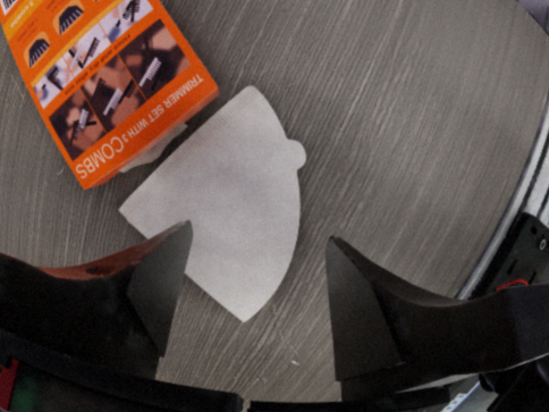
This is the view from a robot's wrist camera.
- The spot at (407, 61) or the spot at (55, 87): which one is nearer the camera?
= spot at (55, 87)
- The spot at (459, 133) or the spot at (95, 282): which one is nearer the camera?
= spot at (95, 282)
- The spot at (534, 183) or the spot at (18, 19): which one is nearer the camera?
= spot at (18, 19)
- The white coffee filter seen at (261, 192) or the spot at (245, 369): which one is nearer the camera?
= white coffee filter seen at (261, 192)
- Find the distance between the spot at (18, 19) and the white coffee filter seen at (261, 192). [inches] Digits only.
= 8.2
